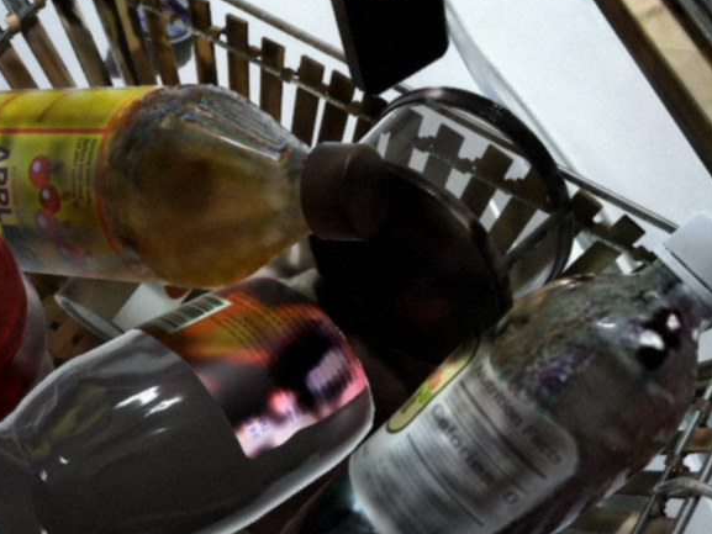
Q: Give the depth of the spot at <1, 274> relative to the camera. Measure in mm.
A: 274 millimeters
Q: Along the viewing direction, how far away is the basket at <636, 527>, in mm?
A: 268 millimeters
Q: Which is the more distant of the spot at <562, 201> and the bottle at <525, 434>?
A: the spot at <562, 201>
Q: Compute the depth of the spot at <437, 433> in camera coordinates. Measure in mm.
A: 278 millimeters
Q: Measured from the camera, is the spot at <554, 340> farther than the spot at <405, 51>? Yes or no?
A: yes
